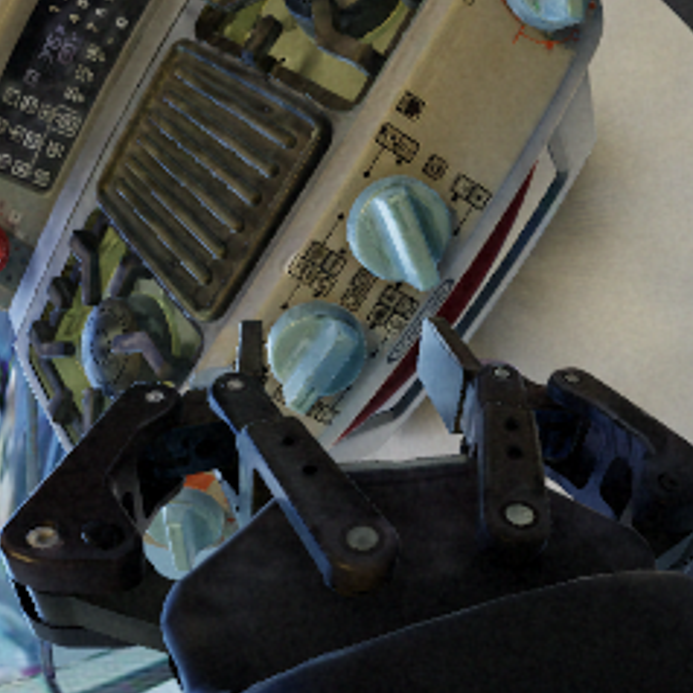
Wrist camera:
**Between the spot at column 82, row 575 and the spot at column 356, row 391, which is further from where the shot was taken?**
the spot at column 356, row 391

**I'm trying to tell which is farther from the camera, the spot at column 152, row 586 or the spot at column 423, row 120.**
the spot at column 423, row 120

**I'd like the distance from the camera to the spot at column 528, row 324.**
approx. 51.1 centimetres

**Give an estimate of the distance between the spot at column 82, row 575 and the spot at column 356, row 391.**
approx. 17.4 centimetres

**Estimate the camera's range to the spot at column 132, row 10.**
approx. 24.1 centimetres

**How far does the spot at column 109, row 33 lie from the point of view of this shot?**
approx. 24.3 centimetres

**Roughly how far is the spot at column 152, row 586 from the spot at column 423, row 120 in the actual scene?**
approx. 17.7 centimetres

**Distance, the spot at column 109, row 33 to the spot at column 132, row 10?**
approx. 2.0 centimetres

